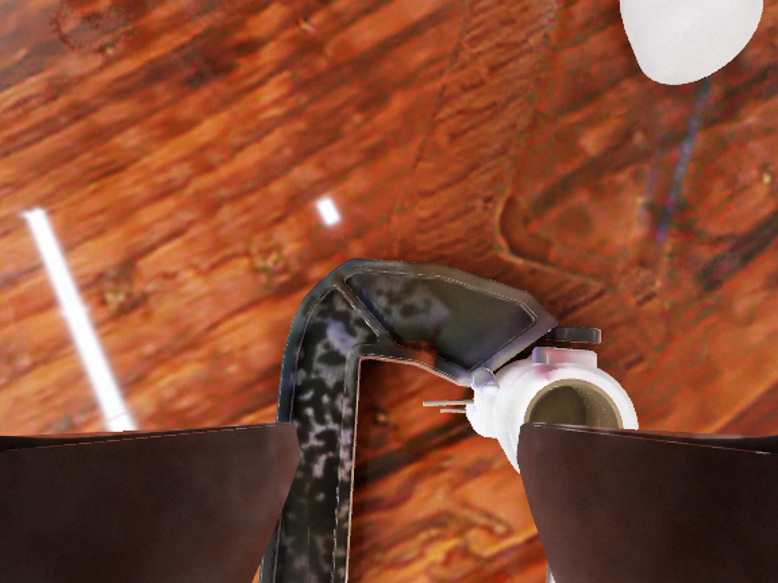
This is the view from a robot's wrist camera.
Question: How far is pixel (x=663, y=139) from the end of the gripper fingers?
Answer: roughly 0.200 meters

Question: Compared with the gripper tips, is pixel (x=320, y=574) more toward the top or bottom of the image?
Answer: bottom

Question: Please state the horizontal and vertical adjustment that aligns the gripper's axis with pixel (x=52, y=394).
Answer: left 0.174 meters; down 0.049 meters

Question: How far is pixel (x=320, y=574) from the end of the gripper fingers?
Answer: roughly 0.105 meters

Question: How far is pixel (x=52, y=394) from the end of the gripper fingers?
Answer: roughly 0.196 meters

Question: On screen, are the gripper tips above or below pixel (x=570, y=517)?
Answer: above

